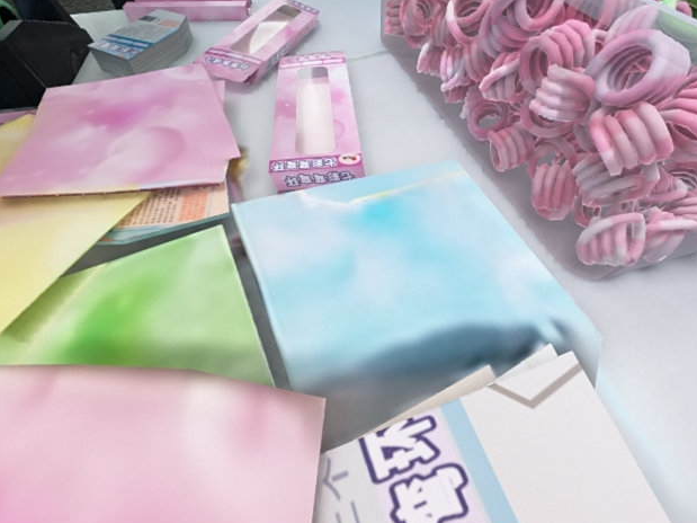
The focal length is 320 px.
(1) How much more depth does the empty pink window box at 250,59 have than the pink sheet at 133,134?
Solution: approximately 103 mm
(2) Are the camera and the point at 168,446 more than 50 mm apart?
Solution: yep
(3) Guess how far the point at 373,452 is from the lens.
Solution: approximately 119 mm
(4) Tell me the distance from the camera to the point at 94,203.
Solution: approximately 212 mm
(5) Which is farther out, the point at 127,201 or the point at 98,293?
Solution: the point at 127,201
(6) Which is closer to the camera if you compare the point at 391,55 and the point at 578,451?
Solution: the point at 578,451
